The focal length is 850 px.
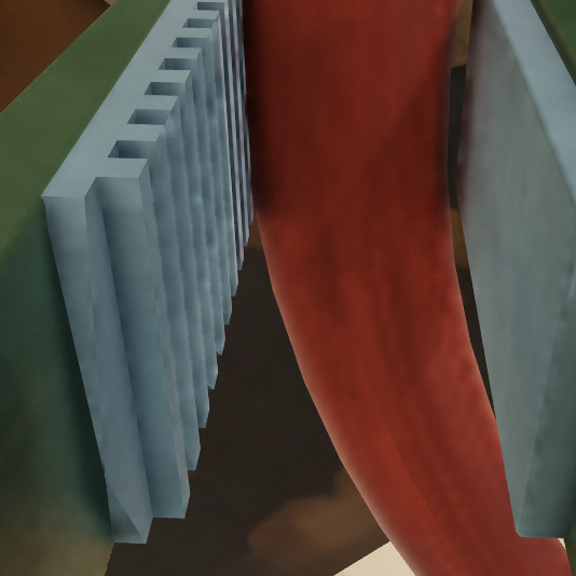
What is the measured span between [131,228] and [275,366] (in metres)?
0.228

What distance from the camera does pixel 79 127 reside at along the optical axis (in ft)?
0.147

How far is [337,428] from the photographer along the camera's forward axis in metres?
0.098

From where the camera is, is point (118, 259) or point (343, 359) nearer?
point (118, 259)

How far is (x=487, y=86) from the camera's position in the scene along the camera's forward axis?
2.63 inches

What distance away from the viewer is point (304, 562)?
0.324 metres

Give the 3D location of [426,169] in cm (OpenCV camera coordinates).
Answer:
(1.3, -1.1, 7.9)

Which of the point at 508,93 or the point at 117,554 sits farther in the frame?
the point at 117,554

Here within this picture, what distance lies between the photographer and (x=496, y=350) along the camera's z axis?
5.9 cm

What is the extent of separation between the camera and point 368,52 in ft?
0.232

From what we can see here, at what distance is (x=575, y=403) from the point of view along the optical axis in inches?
1.73

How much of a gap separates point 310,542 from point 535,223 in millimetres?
287

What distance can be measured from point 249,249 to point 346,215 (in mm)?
165

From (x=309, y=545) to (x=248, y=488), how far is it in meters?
0.037

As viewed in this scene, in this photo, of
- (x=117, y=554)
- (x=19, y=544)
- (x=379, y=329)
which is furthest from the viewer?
(x=117, y=554)

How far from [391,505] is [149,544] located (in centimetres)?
24.0

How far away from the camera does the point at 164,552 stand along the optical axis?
0.326 m

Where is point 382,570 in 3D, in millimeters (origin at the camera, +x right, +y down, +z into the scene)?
(168, 500, 1511)

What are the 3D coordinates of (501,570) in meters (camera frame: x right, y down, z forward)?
(0.027, 0.036, 0.108)

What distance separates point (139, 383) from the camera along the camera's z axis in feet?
0.157

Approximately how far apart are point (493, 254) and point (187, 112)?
0.082ft

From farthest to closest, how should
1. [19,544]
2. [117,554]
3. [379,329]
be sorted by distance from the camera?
[117,554] → [379,329] → [19,544]

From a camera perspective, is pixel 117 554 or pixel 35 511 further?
pixel 117 554
